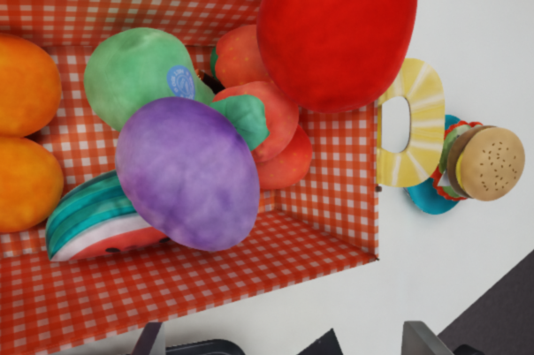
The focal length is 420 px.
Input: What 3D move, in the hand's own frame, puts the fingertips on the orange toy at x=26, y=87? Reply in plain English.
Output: The fingertips will meet the orange toy at x=26, y=87 after a gripper-frame move of 12.5 cm left, 10.0 cm up and 6.8 cm forward.
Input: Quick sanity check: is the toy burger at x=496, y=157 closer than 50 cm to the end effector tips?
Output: yep
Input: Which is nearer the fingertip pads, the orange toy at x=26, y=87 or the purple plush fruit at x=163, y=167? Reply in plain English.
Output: Between the orange toy at x=26, y=87 and the purple plush fruit at x=163, y=167, my fingertips are closest to the purple plush fruit.
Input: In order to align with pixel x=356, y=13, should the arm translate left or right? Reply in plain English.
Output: Relative to my fingers, pixel x=356, y=13 is on my right.
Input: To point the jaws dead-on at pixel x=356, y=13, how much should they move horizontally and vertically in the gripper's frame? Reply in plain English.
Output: The alignment correction needed for pixel x=356, y=13 in the end effector's frame is 3.4 cm right and 12.8 cm up.
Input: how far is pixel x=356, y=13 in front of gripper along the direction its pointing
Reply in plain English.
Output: The approach-axis offset between the TCP and pixel x=356, y=13 is 3.8 cm.
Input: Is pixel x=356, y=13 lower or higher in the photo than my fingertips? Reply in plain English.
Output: In the photo, pixel x=356, y=13 appears higher than the fingertips.
